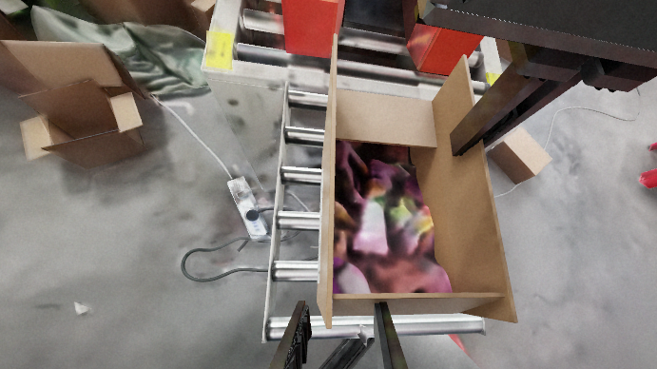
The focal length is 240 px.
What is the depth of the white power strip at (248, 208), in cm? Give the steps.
True span ~ 23.6 cm
Edge pixels: (235, 178), (261, 236)
Span in pixels = sqrt((261 - 235)**2 + (236 - 178)**2) = 64 px
Distance = focal length * true span / span in pixels = 240 * 23.6 / 64 = 88.5 cm
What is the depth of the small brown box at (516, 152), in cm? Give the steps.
True span ~ 20.2 cm
Edge pixels: (504, 138), (536, 174)
Span in pixels = sqrt((536 - 504)**2 + (174 - 138)**2) = 48 px
Distance = focal length * true span / span in pixels = 240 * 20.2 / 48 = 101.0 cm
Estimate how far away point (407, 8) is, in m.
0.421
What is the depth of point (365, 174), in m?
0.252
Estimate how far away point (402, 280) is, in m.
0.191
